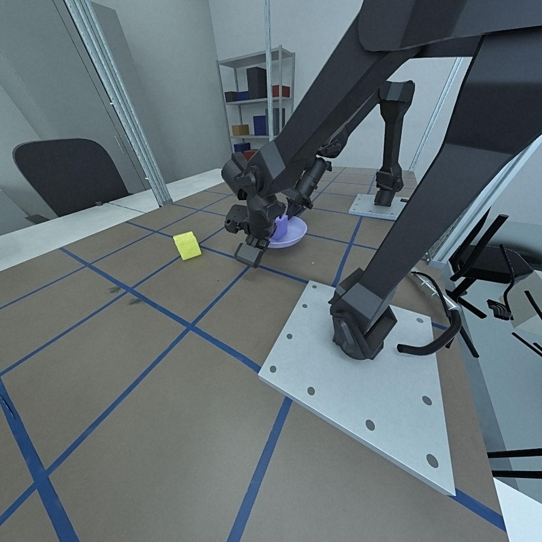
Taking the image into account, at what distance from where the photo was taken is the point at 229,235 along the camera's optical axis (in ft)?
2.18

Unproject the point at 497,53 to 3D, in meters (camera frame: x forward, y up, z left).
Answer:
(0.081, 0.102, -0.106)

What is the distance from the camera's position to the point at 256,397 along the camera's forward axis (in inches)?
10.81

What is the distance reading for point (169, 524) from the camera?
0.627 ft

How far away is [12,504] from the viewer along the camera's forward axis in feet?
0.68

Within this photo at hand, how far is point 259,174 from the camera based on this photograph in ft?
0.81

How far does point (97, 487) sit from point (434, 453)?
409 mm

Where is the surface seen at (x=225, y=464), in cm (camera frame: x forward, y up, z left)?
(22.3, -24.9, 5.8)

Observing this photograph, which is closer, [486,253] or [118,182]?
[486,253]

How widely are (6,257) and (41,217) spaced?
2.235ft

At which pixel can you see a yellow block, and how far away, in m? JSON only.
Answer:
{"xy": [190, 246], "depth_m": 0.545}

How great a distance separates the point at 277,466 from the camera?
0.22 m

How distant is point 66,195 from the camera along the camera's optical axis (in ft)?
3.67

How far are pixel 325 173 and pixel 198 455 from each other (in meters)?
1.54

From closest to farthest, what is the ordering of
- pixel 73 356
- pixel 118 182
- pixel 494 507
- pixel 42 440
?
pixel 494 507 < pixel 42 440 < pixel 73 356 < pixel 118 182

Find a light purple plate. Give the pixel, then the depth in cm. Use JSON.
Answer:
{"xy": [295, 225], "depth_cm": 60.8}

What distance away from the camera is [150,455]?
9.10 inches

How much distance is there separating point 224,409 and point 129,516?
0.13 meters

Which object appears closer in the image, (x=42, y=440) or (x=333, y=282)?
(x=42, y=440)
